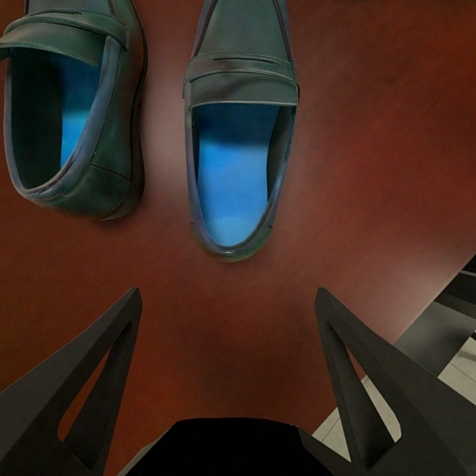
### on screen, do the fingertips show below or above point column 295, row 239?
Below.

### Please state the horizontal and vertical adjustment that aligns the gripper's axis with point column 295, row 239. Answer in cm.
7.0 centimetres to the right, 6.2 centimetres down.

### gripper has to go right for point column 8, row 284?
Nope.

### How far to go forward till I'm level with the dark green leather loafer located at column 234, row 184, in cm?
12.5 centimetres.

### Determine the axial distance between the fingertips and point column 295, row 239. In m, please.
0.121 metres.

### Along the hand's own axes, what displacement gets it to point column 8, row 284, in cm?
23.3 centimetres to the left, 10.6 centimetres down, 10.0 centimetres forward.

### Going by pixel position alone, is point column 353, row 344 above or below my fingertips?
Below.

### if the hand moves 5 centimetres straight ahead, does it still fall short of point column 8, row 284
Yep.

